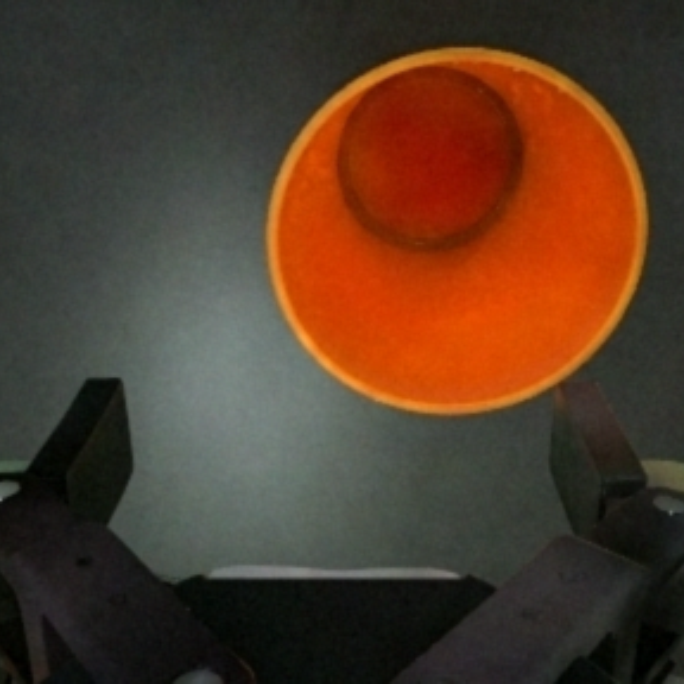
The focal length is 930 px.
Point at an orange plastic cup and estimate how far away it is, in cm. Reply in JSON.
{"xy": [447, 279], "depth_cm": 25.4}
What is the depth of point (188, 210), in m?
0.272
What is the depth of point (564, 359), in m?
0.201
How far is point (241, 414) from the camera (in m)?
0.299
